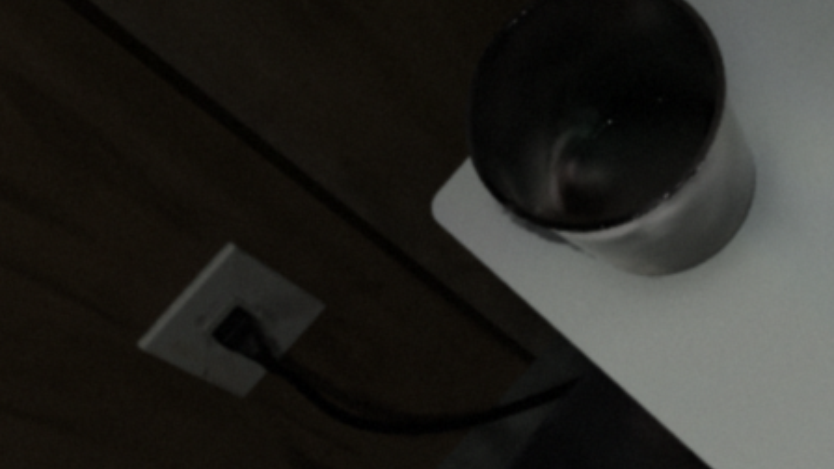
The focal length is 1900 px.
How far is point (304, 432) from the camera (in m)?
1.365
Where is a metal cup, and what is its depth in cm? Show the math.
Location: (632, 67)
Opposite edges: (476, 174), (729, 94)
Span in the image = sqrt((729 - 476)**2 + (174 - 94)**2) = 265 px
Actual span ~ 7.0 cm
Distance = focal length * actual span / span in the image = 1900 * 7.0 / 265 = 50.2 cm
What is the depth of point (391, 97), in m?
1.138
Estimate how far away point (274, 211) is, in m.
1.132
